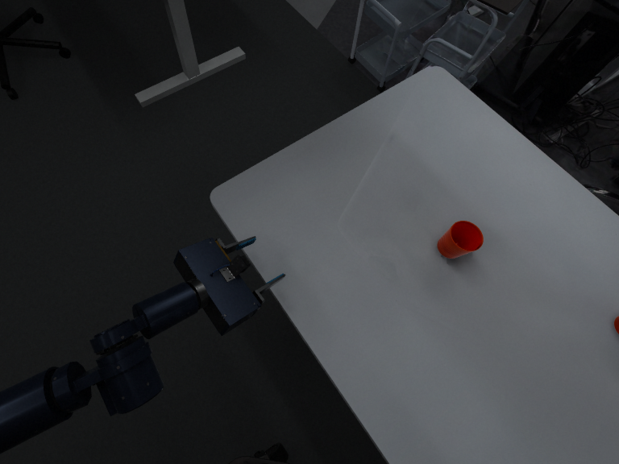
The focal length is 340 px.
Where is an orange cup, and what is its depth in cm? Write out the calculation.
Position in the image: (459, 245)
Edges: (453, 224), (465, 254)
Size in pixels = √((465 - 453)² + (254 - 224)²) = 32 px
Physical size ≈ 6.8 cm
Distance from the camera = focal length · physical size / size in pixels = 340 · 6.8 / 32 = 72.2 cm
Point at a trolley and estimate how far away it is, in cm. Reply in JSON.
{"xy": [457, 49], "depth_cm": 142.5}
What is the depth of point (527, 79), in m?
1.67
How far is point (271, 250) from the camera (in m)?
0.77
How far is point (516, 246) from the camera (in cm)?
78.1
